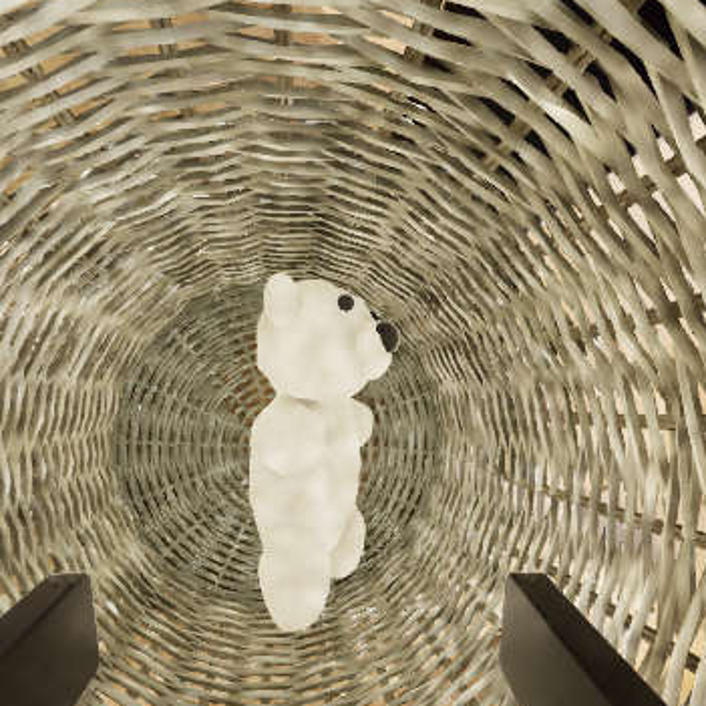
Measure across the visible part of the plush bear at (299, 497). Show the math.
Actual size ~ 12.5 cm
Edge pixels: (277, 623), (336, 287)
Size in pixels = sqrt((336 - 277)**2 + (623 - 287)**2) = 341 px
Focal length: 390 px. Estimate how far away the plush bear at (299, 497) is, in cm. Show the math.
Depth = focal length * actual size / size in pixels = 390 * 12.5 / 341 = 14.3 cm
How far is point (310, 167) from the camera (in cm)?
12.5
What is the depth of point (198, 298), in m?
0.204
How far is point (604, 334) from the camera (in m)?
0.109
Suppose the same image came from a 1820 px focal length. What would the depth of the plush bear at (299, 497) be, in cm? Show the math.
Depth = focal length * actual size / size in pixels = 1820 * 12.5 / 341 = 66.7 cm
